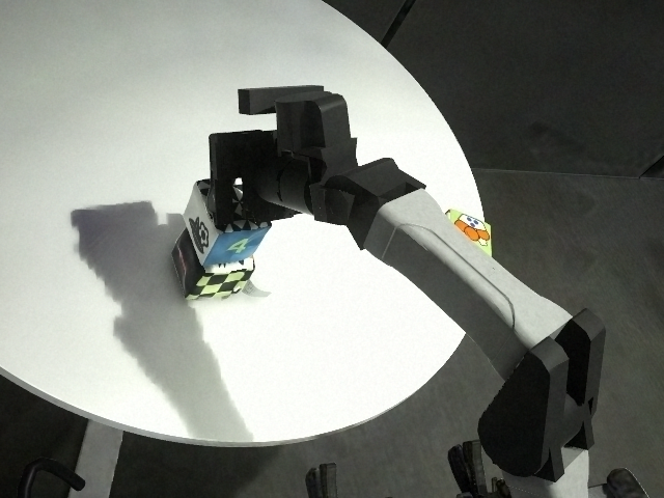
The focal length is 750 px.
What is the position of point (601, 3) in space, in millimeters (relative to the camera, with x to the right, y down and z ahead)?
(741, -676, 2060)

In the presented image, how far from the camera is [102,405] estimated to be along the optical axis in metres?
0.87

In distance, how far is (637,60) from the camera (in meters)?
2.34

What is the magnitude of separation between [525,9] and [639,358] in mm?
1193

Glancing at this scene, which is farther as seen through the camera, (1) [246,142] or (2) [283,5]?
(2) [283,5]

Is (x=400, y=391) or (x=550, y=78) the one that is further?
(x=550, y=78)

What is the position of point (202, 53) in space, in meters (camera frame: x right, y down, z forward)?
(-0.222, -0.336, 1.287)

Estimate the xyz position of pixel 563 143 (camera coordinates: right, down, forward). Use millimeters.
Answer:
(820, -373, 2647)

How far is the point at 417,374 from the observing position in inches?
42.89

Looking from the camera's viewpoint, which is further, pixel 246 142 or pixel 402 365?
pixel 402 365

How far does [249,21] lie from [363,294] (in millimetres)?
590

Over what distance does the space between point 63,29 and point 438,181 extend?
0.68 meters

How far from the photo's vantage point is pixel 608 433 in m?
2.20

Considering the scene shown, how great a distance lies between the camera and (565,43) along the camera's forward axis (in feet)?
7.10

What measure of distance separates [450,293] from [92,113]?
69.9 centimetres

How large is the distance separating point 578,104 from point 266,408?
1872 millimetres

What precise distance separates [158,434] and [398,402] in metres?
0.34

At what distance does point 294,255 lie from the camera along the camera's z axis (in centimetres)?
111.9

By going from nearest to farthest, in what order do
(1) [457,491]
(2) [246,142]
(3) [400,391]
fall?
(2) [246,142], (3) [400,391], (1) [457,491]

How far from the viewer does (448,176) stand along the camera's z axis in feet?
4.51

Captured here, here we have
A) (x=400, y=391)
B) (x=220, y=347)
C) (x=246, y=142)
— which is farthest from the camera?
(x=400, y=391)

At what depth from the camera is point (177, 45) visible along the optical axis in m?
1.27

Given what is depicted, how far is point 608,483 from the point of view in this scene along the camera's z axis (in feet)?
3.42
